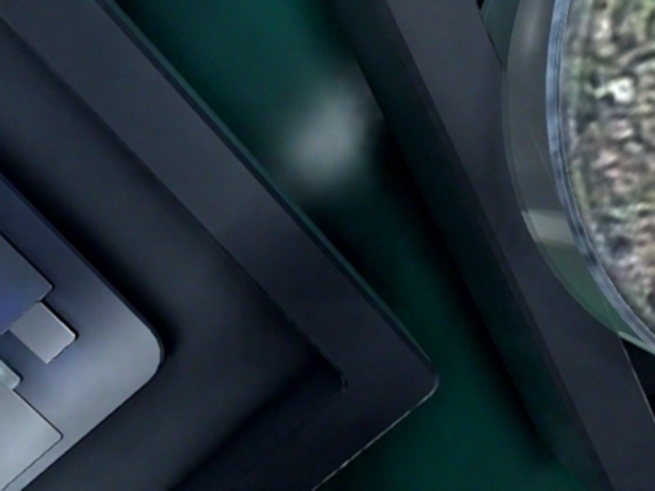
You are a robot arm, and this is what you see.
distance camera to the spot at pixel column 529, row 260 - 8 cm
the spot at pixel column 49, row 17 / the spot at pixel column 307, row 400 distance - 8 cm
camera depth of the spot at pixel column 49, row 17 - 7 cm
the spot at pixel column 288, row 462 observed depth - 9 cm
the spot at pixel column 307, row 400 z-depth - 9 cm
3D dist the spot at pixel column 111, row 181 to the spot at pixel column 171, row 55 - 3 cm
